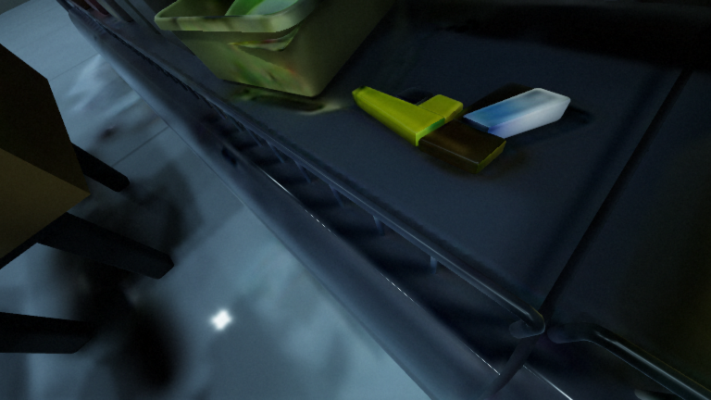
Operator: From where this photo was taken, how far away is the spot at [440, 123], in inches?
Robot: 5.9 inches.
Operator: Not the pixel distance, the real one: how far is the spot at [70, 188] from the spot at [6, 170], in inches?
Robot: 1.2 inches.
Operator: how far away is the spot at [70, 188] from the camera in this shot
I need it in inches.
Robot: 7.6 inches.
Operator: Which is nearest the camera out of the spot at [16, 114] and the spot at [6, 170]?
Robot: The spot at [6, 170].
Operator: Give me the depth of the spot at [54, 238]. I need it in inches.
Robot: 9.4 inches.
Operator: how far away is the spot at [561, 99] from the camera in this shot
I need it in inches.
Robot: 5.3 inches.
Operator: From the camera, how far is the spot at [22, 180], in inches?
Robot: 6.8 inches.
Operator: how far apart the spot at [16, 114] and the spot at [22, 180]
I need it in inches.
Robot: 3.6 inches.
